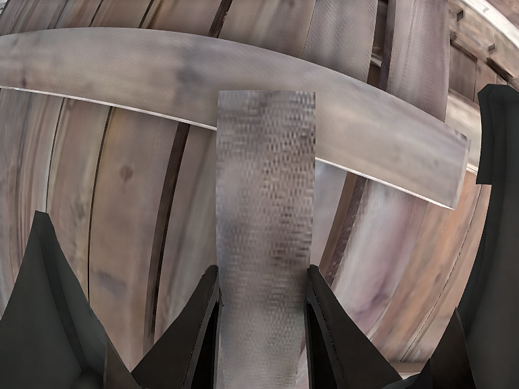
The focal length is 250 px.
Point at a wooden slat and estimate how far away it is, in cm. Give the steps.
Pixel: (276, 132)
Edges: (216, 239), (311, 239)
Size in the image = 311 − 216 = 95 px
Physical size ≈ 4.0 cm
Distance from the camera = focal length × physical size ÷ size in the image = 250 × 4.0 ÷ 95 = 10.5 cm
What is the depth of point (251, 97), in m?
0.10
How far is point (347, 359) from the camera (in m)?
0.06
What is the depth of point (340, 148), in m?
0.13
